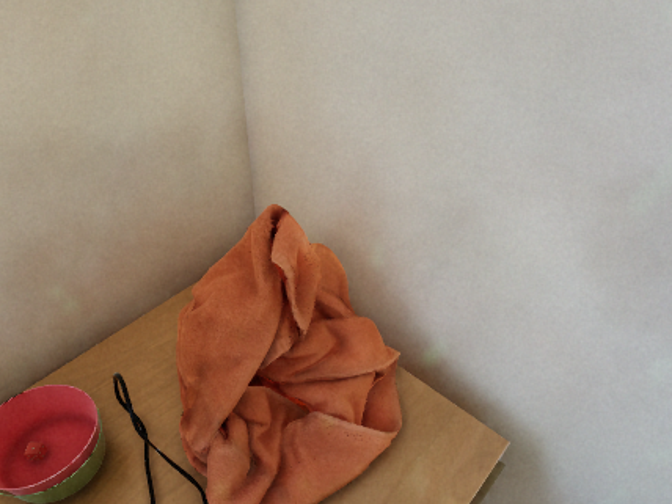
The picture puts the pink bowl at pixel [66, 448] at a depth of 0.472 m.
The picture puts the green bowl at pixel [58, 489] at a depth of 0.419 m.
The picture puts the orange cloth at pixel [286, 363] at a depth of 0.493 m.
